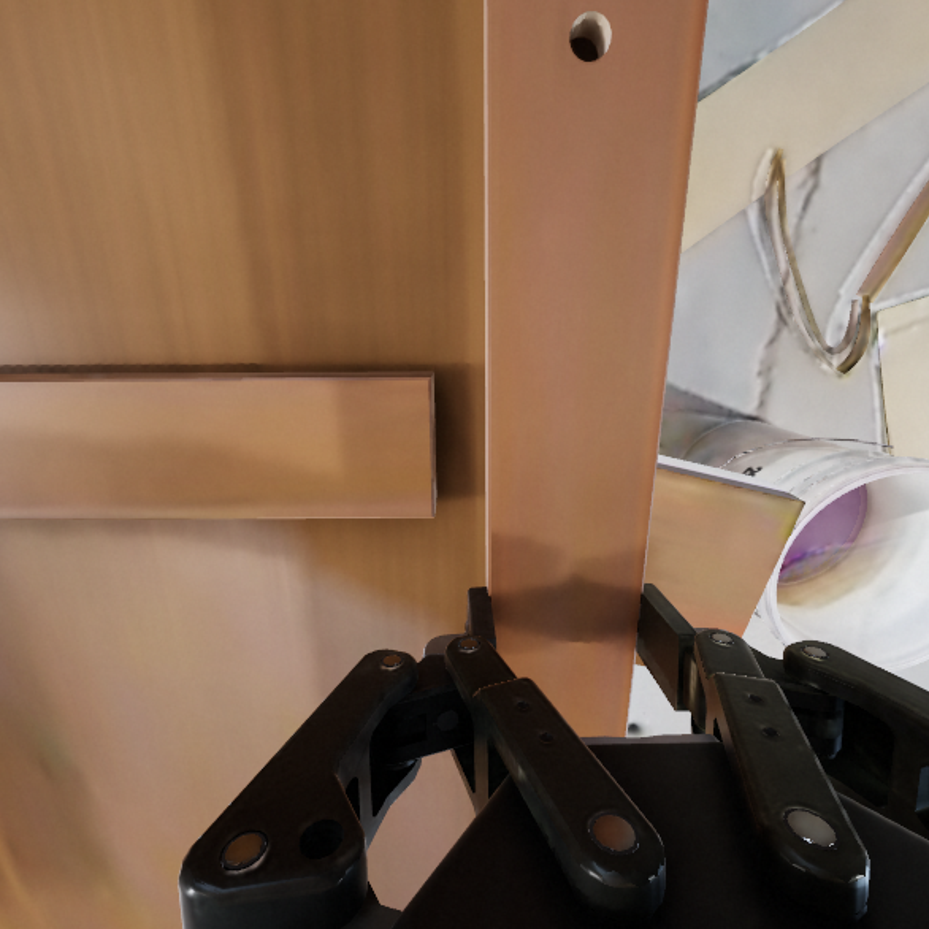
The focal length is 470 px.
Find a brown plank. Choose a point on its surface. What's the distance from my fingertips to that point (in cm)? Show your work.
Where the fingertips would meet: pixel (558, 609), depth ~ 16.2 cm
Brown plank: pixel (194, 420), depth ~ 16.4 cm
Forward = object depth - fingertip depth = 16.4 - 16.2 = 0.2 cm
Right of the fingertips ~ -12.5 cm
Down from the fingertips ~ -6.4 cm
Total distance = sqrt(forward**2 + right**2 + down**2) = sqrt(0.2**2 + (-12.5)**2 + (-6.4)**2) = 14.0 cm
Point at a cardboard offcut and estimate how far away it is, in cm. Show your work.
Position in the image: (858, 35)
Opposite edges: (811, 24), (874, 117)
Apparent span = sqrt((874 - 811)**2 + (117 - 24)**2) = 112 px
Real span ~ 18.4 cm
Depth = focal length * real span / apparent span = 470 * 18.4 / 112 = 77.2 cm
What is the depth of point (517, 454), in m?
0.134
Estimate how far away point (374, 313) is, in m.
0.171
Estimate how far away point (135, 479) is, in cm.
17.0
